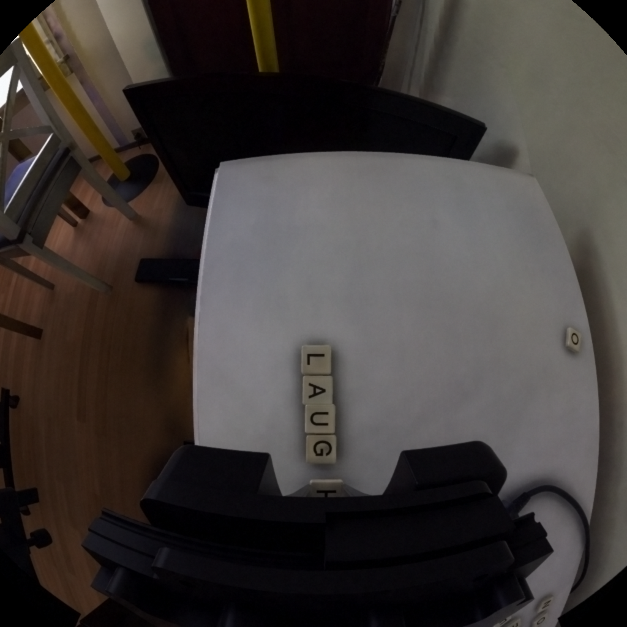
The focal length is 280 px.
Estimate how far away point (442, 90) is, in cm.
55.5
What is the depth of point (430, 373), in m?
0.177
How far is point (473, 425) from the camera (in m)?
0.165
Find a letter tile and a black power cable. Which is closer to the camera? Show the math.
Letter tile: at (314, 392), depth ~ 17.1 cm
Black power cable: at (515, 504), depth ~ 13.3 cm
Comparison: 13.3 < 17.1
Closer to the camera: black power cable
